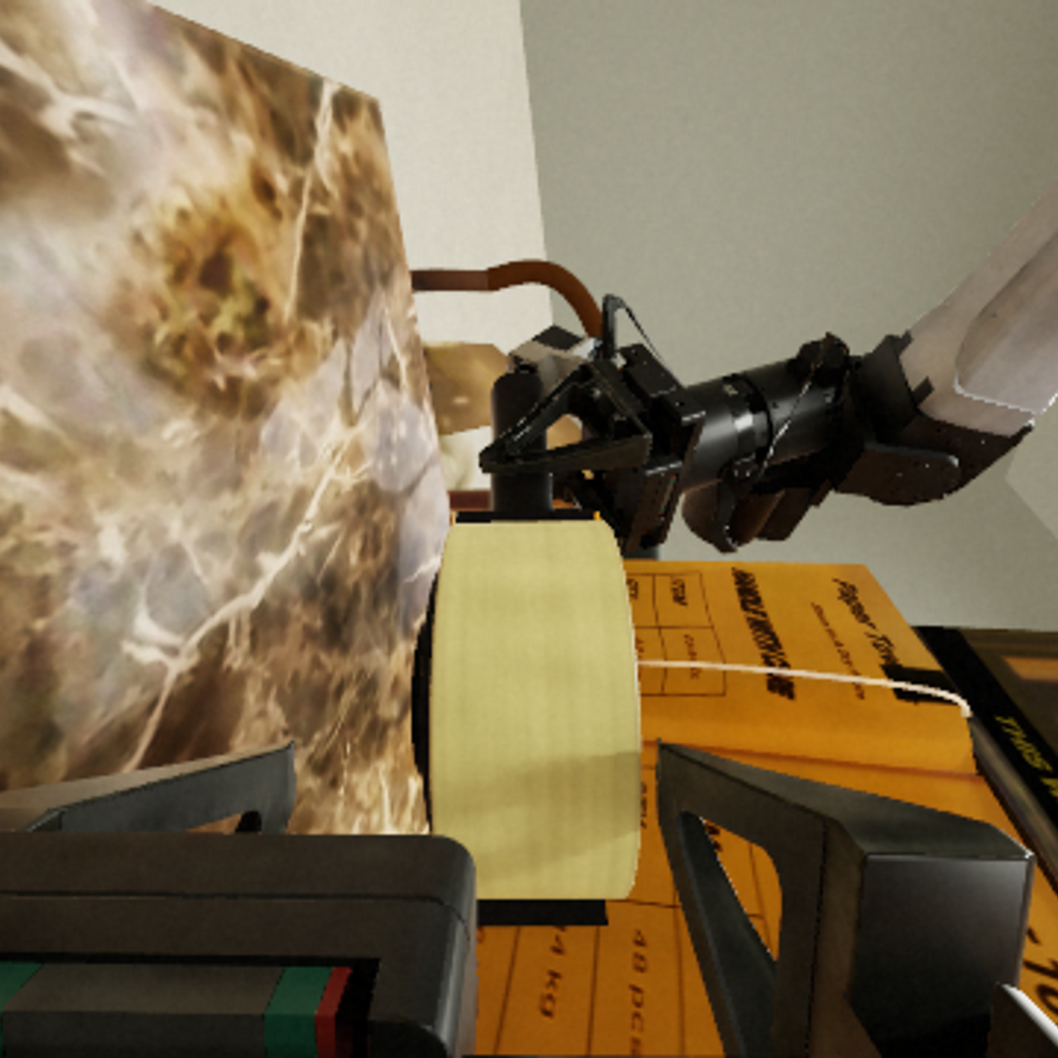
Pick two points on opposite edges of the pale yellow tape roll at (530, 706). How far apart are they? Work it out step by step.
Actual size ~ 9.6 cm
Edges: (534, 523), (534, 898)
Apparent size = 898 - 523 = 375 px
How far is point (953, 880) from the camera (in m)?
0.061
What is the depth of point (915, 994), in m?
0.062
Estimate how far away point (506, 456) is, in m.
0.283
